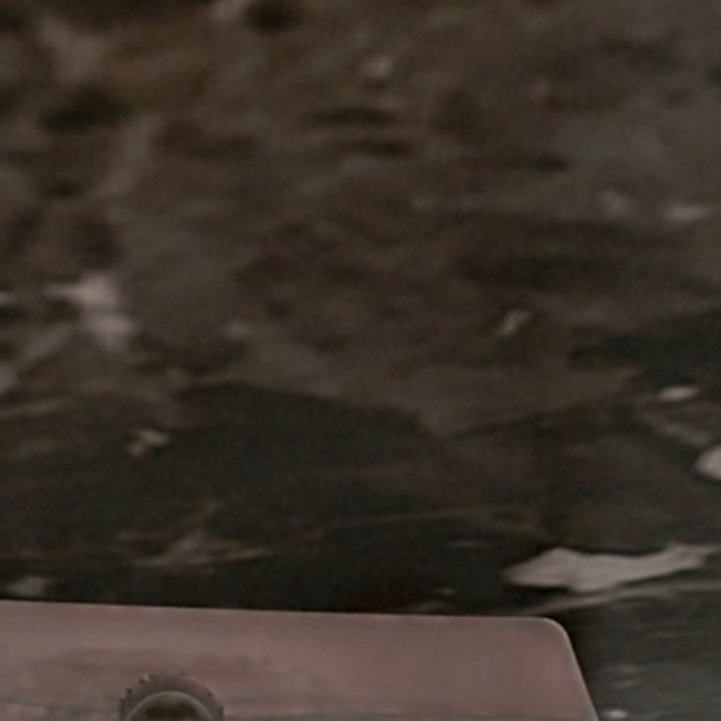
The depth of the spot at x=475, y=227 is 6.4 centimeters.
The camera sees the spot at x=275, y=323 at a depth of 6.8 centimeters.
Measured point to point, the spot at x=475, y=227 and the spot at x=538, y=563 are 3.1 centimeters apart.
